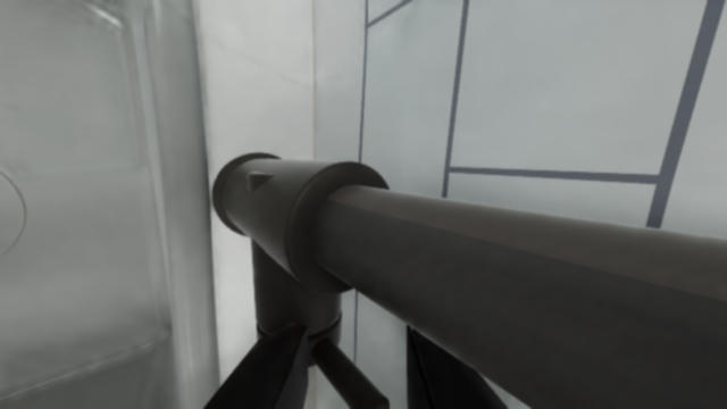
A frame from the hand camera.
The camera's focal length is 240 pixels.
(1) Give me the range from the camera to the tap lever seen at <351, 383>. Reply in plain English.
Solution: 5.9 centimeters, roughly.
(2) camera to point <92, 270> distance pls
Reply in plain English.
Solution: Roughly 11.9 centimeters from the viewpoint.
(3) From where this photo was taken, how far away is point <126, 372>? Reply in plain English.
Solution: I'd estimate 12.5 centimeters.
